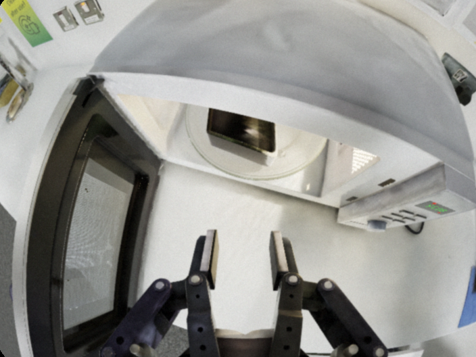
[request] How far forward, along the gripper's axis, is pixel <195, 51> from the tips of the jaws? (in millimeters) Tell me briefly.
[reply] Still 72mm.
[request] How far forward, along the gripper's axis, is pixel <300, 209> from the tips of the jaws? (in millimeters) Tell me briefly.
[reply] Still 183mm.
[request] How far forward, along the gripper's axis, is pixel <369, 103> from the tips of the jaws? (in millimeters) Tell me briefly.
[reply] Still 39mm.
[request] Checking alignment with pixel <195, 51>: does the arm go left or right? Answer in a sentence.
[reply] For pixel <195, 51>, it's left.
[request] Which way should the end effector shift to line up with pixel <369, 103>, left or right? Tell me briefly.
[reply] Right, no doubt.
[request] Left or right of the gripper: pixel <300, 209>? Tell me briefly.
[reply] Going by the photo, right.
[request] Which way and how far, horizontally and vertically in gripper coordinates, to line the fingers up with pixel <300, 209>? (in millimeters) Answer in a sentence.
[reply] Move 104mm right and 118mm down.
